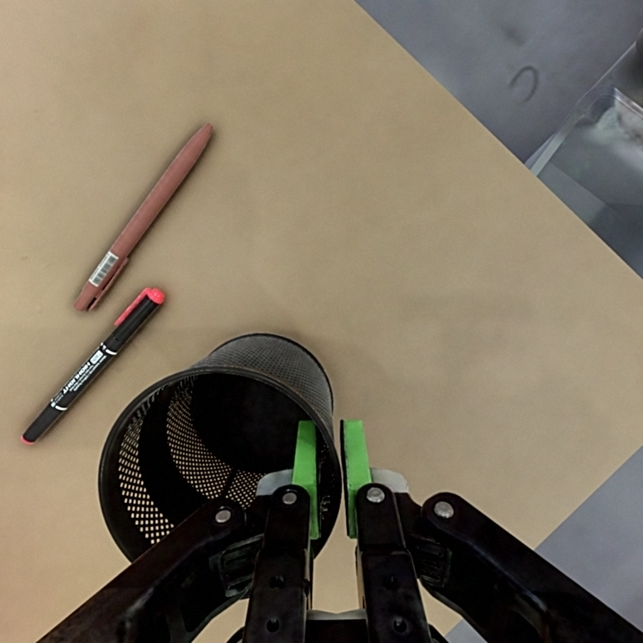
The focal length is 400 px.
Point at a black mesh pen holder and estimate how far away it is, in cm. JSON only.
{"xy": [288, 387], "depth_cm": 13.2}
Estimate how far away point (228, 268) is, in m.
0.257
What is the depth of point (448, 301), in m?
0.256
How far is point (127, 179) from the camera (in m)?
0.254
